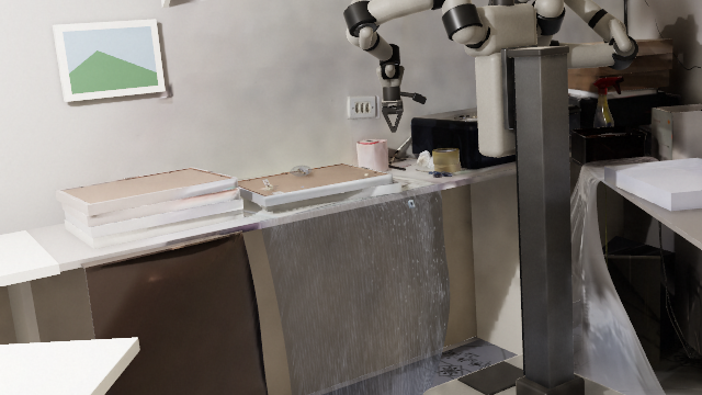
camera to the black open-topped bin at (585,155) distance pls
Measure in cm. A rough figure will do. Number only.
252

Is the spot at (494,377) nearer to the point the photo was taken from than the white rectangular slab at (686,191)?
no

Find how much deeper the spot at (622,11) is than the spot at (124,133) in this image. Measure in cm. A rough figure will do. Number only.
111

how far away is the spot at (321,169) from the white rectangular slab at (686,191)
Measure in cm. A rough figure will do. Number only.
114

Depth to the spot at (564,72), please. Measure in cm. A rough figure will do. Number only.
201

what's the real distance the spot at (494,377) to the spot at (629,219)
Measure in cm. A rough figure will do. Number only.
155

